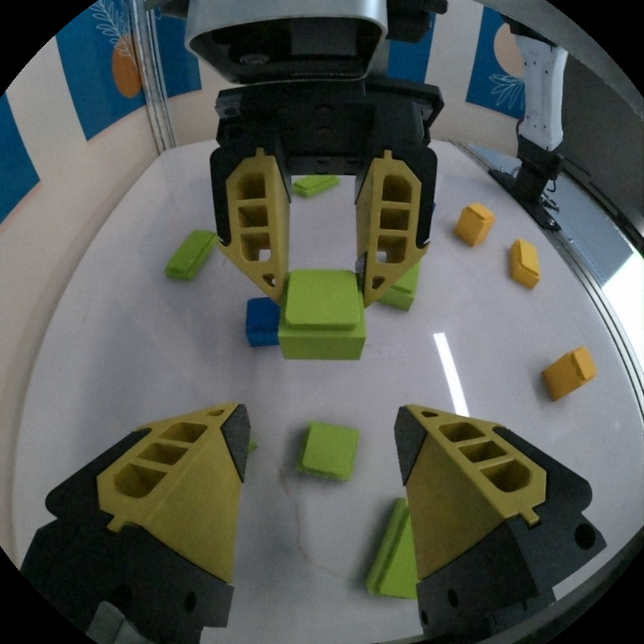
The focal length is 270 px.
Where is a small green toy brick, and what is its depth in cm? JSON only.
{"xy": [327, 307], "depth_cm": 9.7}
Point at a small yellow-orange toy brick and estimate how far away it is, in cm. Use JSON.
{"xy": [580, 363], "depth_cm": 14.9}
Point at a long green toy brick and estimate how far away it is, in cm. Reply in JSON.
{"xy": [199, 251], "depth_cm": 24.7}
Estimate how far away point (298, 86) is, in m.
0.076
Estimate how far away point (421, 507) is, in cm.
6.5
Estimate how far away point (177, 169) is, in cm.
40.1
